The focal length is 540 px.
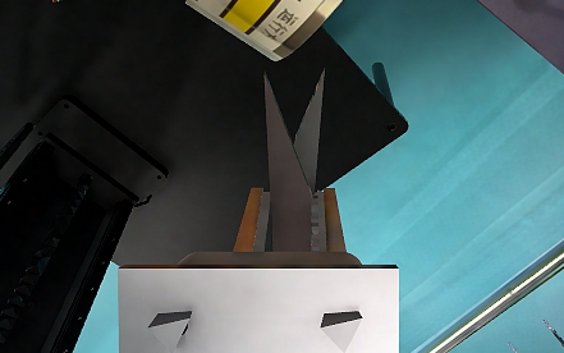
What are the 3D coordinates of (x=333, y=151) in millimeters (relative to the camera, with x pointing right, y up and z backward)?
(70, 34, -736)

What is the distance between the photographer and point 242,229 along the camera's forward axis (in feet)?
0.49

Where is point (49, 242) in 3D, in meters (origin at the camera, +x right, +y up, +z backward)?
(-0.253, -0.072, -0.604)

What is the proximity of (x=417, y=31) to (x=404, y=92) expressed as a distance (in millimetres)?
124

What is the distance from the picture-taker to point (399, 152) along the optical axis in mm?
1120

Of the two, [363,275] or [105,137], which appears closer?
[363,275]

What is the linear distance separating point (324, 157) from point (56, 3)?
1.234ft

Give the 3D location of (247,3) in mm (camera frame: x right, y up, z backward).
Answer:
(-18, 90, -281)

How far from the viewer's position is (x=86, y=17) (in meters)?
0.64

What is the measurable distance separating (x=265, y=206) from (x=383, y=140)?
22.84 inches

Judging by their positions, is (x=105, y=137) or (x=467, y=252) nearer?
(x=105, y=137)

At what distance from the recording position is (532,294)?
1356mm

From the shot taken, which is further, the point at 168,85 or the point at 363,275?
the point at 168,85

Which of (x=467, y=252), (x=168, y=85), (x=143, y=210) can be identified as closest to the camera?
(x=168, y=85)

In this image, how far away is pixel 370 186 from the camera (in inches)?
46.24

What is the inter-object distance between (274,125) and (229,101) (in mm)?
557

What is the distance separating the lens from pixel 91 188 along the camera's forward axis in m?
0.72

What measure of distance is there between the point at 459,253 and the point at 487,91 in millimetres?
433

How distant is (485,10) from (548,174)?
40.9 cm

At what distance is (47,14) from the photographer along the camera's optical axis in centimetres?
64.1

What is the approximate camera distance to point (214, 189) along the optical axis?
783 mm

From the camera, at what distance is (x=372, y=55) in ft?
3.27

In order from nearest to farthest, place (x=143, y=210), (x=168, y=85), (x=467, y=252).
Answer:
(x=168, y=85), (x=143, y=210), (x=467, y=252)
